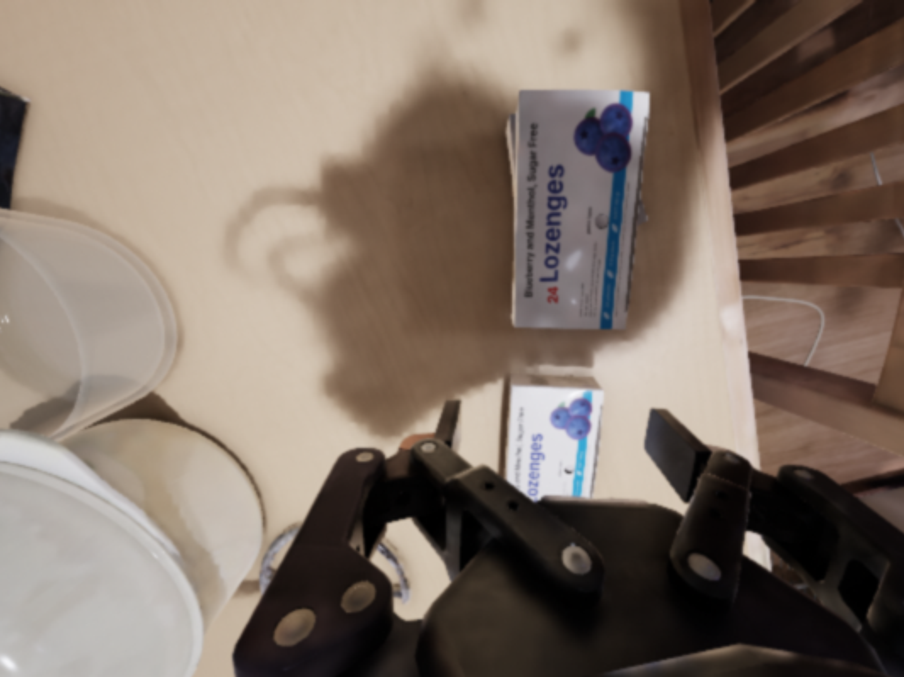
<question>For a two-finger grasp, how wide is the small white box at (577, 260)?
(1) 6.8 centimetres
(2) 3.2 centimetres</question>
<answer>1</answer>
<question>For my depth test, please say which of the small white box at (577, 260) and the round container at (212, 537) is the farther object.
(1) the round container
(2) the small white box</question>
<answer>1</answer>
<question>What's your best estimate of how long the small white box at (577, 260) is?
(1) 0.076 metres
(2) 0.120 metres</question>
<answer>2</answer>
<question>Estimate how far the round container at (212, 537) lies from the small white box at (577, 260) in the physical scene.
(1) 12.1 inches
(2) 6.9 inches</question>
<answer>1</answer>
